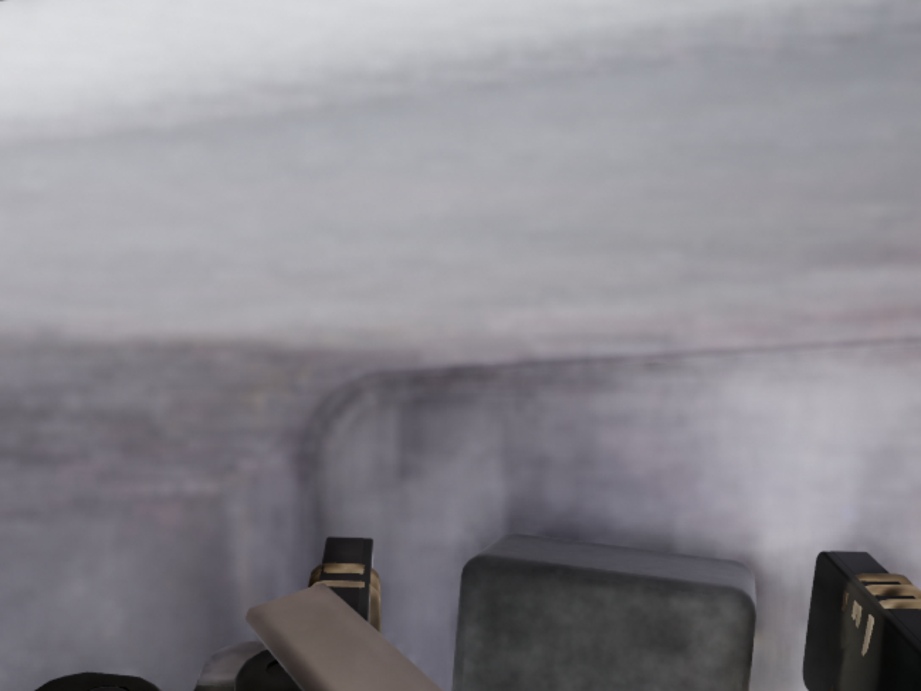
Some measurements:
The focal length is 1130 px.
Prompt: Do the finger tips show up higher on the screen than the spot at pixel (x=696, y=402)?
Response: no

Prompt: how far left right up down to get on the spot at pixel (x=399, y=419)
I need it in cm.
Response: left: 2.9 centimeters, up: 1.8 centimeters

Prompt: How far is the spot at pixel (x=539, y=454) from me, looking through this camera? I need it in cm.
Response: roughly 19.1 centimeters

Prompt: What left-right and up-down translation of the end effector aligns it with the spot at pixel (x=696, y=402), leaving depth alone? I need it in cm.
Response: right: 1.9 centimeters, up: 2.4 centimeters

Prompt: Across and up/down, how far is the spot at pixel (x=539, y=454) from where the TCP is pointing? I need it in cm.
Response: left: 0.5 centimeters, up: 1.4 centimeters

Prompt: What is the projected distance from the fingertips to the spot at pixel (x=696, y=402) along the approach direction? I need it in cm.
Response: roughly 1.9 centimeters

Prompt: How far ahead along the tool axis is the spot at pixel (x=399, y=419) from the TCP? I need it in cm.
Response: roughly 3.2 centimeters

